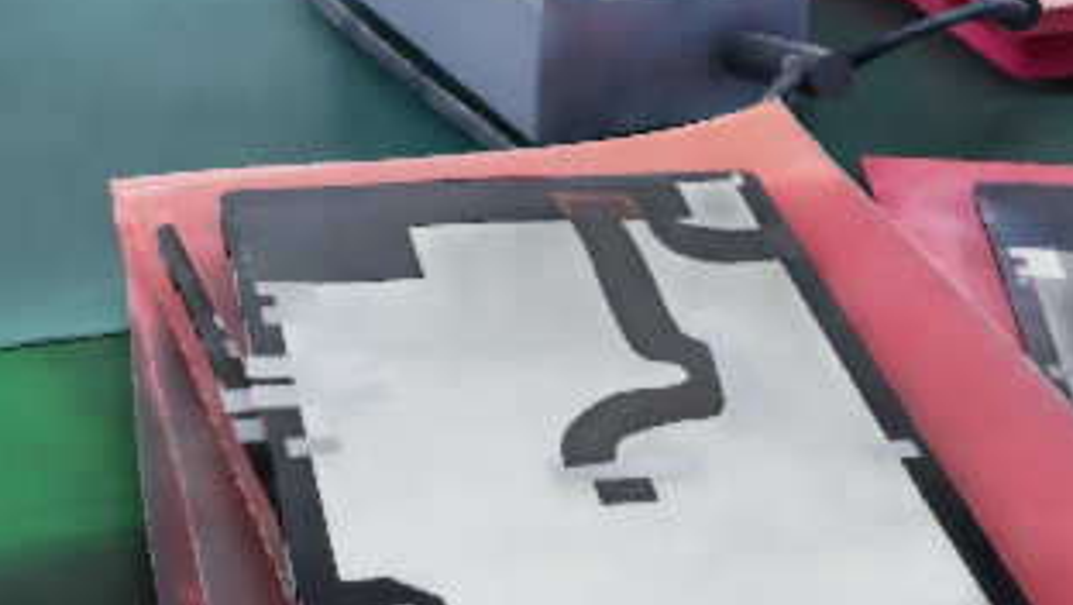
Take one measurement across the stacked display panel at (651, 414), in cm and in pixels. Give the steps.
True size ≈ 15.1 cm
Opposite edges: (269, 445), (893, 395)
Size in the image = √((893 - 269)² + (445 - 395)²) = 626 px
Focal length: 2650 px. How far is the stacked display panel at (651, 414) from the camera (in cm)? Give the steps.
Distance = focal length × true size / size in the image = 2650 × 15.1 / 626 = 63.9 cm
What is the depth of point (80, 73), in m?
0.986
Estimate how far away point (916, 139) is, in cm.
96.5
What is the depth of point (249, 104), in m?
0.967
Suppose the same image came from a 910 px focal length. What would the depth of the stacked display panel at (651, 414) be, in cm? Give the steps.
Distance = focal length × true size / size in the image = 910 × 15.1 / 626 = 22.0 cm
